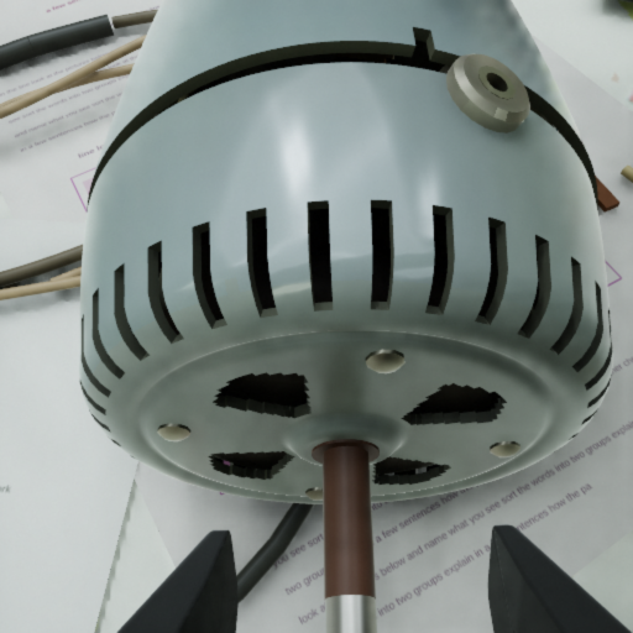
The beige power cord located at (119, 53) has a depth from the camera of two hundred thirty-six millimetres.
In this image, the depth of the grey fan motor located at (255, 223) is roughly one hundred eight millimetres.
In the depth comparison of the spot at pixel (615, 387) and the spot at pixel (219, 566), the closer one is the spot at pixel (219, 566).
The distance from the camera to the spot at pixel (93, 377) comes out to one hundred eleven millimetres.
